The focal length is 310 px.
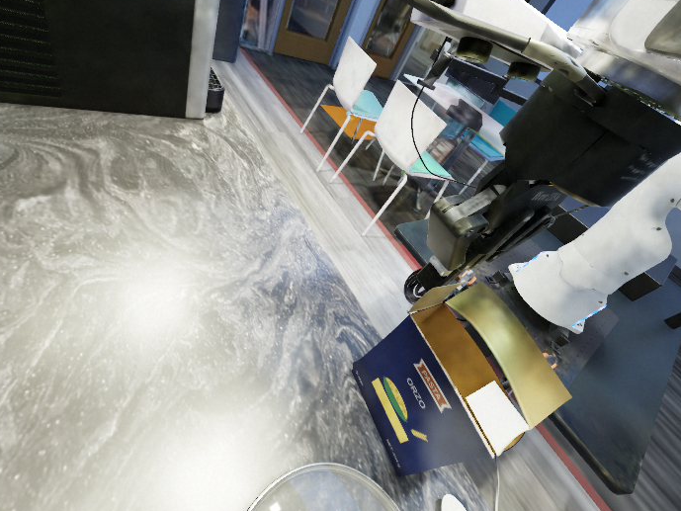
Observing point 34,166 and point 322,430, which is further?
point 34,166

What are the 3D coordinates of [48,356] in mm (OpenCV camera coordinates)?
(-248, 82, 243)

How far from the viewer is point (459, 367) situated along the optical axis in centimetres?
29.6

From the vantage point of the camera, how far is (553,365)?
2.103 feet

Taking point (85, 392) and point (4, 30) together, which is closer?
point (85, 392)

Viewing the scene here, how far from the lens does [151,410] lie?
0.835 ft

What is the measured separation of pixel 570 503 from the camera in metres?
1.43

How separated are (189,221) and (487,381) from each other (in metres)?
0.37

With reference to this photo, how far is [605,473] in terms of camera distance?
56.0cm

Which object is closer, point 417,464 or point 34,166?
point 417,464

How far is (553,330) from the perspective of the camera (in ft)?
2.32

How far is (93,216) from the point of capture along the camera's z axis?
0.33m

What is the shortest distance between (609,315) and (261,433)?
0.99m

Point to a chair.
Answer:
[401, 141]

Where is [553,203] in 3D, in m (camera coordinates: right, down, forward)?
(0.141, -0.038, 0.222)

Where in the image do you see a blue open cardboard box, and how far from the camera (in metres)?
[439, 384], 0.260 metres

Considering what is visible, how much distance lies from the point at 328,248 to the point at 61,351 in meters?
1.54

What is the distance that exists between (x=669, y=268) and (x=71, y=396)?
5.163 feet

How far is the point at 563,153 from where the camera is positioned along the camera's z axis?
0.16m
